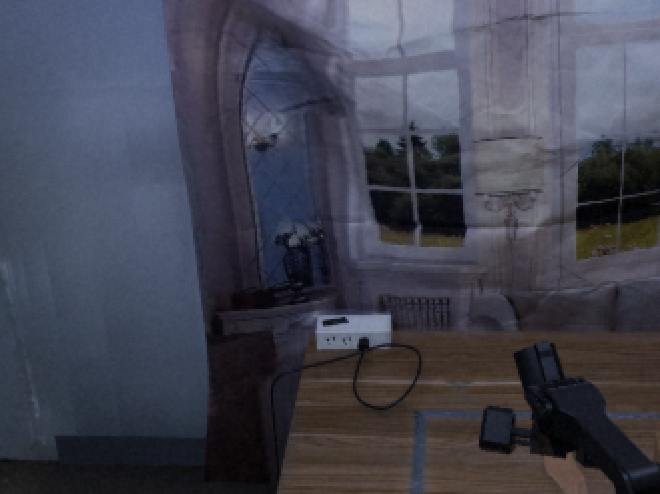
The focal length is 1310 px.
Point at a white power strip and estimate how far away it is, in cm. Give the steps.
Position in the image: (370, 336)
Edge pixels: (315, 333), (392, 333)
Size in the image = 392 - 315 = 77 px
Real size ~ 14.4 cm
Depth = focal length * real size / size in the image = 1310 * 14.4 / 77 = 245.0 cm
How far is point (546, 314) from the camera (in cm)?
246.6
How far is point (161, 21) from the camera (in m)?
3.011
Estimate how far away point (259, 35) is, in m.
2.236
